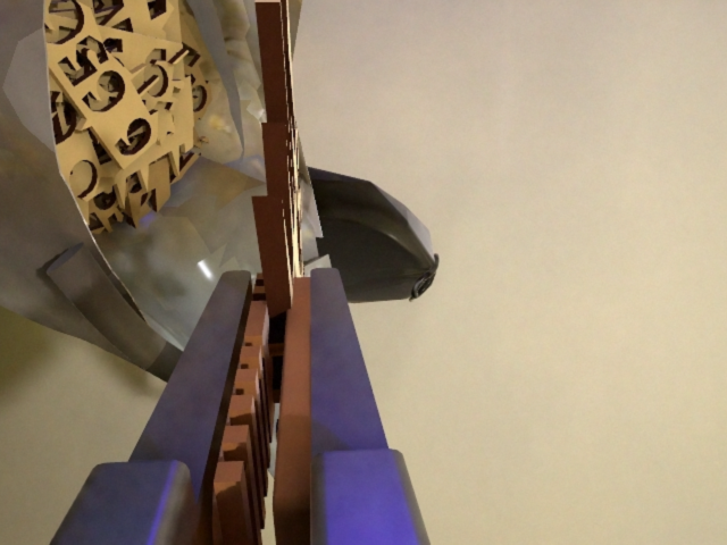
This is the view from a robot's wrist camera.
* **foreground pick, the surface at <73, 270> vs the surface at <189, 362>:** surface at <189, 362>
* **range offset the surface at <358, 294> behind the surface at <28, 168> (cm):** 32.1
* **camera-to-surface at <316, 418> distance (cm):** 4.4
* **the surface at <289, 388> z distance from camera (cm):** 4.9
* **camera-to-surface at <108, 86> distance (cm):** 20.7
